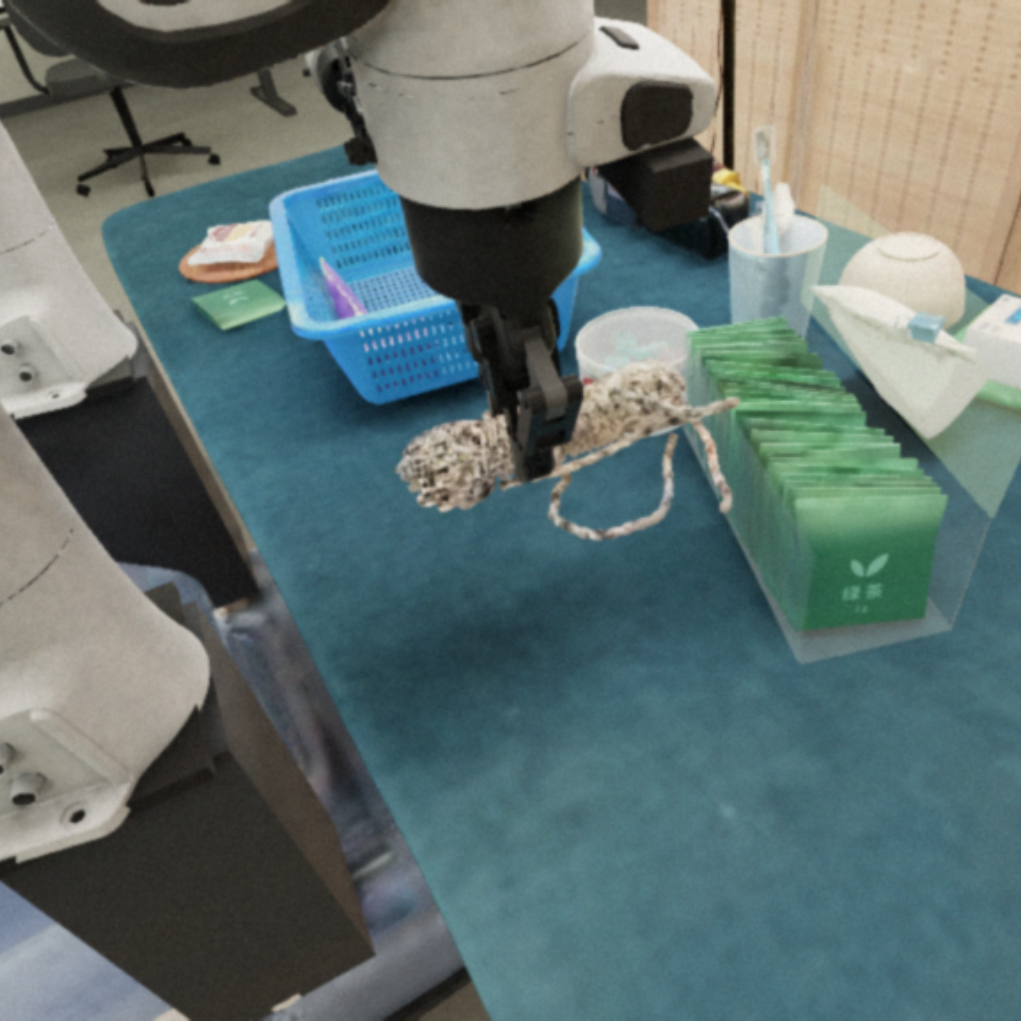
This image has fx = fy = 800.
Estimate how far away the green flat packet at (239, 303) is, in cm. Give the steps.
Real size ~ 8.2 cm
Endpoints: (203, 315), (274, 292)
Apparent size = sqrt((274 - 203)**2 + (315 - 292)**2) = 75 px
Distance = focal length * real size / apparent size = 800 * 8.2 / 75 = 87.5 cm
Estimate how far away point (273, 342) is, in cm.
84.3
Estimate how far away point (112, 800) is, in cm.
44.6
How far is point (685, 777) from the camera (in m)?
0.434
